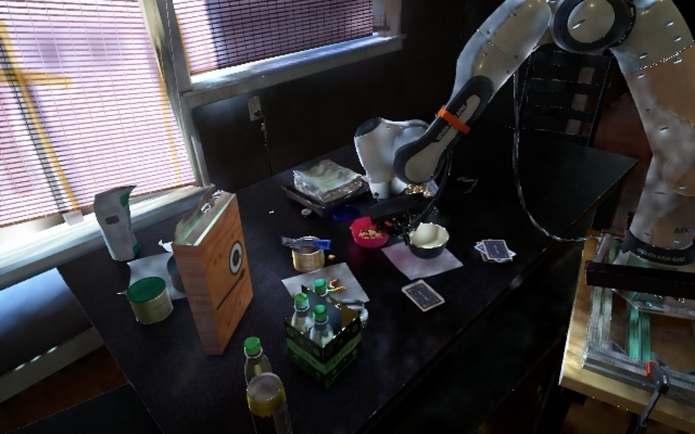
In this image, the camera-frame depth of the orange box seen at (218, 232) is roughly 866mm.
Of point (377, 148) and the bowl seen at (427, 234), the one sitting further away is the bowl seen at (427, 234).
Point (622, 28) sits 719mm from the camera.
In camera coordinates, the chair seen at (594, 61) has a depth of 2121mm.
